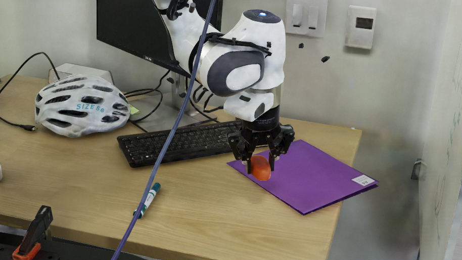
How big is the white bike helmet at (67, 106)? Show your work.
Real span ≈ 23.8 cm
Endpoints: (34, 112), (125, 97)
Span in the image = sqrt((125 - 34)^2 + (112 - 97)^2) = 92 px
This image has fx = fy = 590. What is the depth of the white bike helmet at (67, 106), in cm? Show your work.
Depth = focal length * real span / span in the image = 590 * 23.8 / 92 = 152.6 cm
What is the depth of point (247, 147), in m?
1.209
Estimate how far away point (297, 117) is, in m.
1.816
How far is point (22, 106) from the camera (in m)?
1.707
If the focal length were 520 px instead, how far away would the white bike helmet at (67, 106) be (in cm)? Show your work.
Depth = focal length * real span / span in the image = 520 * 23.8 / 92 = 134.5 cm
